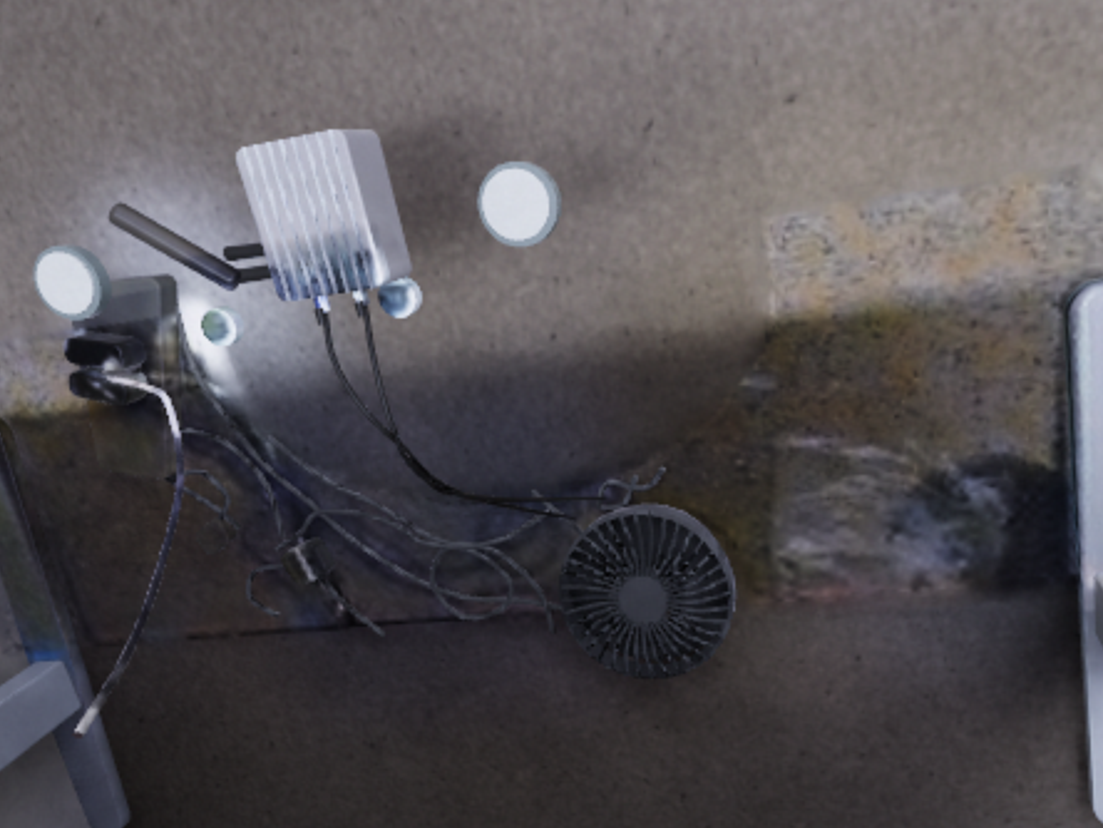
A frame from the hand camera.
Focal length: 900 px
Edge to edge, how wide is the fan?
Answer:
8.3 inches
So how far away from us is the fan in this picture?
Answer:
40.6 inches
